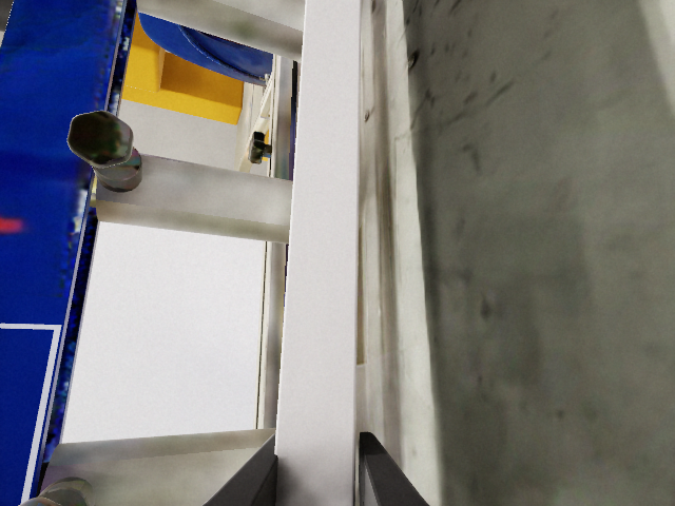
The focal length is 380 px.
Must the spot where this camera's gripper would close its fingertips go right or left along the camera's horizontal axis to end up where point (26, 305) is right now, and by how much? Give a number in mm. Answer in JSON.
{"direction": "left", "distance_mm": 172}

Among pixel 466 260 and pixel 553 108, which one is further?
pixel 466 260

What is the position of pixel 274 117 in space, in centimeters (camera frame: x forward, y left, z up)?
(46.9, 7.7, 16.7)

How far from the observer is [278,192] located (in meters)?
0.295

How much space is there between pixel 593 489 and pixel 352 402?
111 millimetres

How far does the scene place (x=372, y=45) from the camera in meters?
0.333

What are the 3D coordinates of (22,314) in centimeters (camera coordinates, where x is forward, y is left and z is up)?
(21.3, 17.6, -3.4)

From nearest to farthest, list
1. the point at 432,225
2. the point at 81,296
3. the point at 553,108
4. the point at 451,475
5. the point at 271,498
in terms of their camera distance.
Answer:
the point at 271,498 < the point at 553,108 < the point at 451,475 < the point at 432,225 < the point at 81,296

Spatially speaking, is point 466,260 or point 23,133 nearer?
point 466,260

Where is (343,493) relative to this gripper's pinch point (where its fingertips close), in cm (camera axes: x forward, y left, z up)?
(-1.9, -0.4, 0.3)

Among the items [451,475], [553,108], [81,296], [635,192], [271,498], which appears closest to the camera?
[271,498]

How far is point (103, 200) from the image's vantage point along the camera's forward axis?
0.824 feet

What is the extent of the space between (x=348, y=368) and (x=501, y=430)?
0.124 m

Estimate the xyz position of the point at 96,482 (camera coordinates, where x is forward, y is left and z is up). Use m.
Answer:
(0.210, 0.133, -0.126)

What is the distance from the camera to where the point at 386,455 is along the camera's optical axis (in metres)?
0.074

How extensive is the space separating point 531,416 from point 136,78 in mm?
1448

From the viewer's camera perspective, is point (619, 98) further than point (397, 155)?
No

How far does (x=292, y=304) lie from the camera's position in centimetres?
8.3

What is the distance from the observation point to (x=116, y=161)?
0.702 feet

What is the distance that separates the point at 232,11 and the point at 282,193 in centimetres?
17.3

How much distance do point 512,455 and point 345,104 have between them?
15.5cm

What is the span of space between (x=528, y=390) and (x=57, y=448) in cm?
25.5

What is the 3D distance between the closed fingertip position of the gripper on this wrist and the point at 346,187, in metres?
0.064

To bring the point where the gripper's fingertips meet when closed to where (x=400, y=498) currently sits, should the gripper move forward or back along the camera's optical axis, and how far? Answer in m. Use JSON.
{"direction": "back", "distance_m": 0.033}

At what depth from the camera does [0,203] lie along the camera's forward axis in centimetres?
22.1

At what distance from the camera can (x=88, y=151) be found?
0.205 metres

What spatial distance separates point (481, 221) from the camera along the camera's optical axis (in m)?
0.190
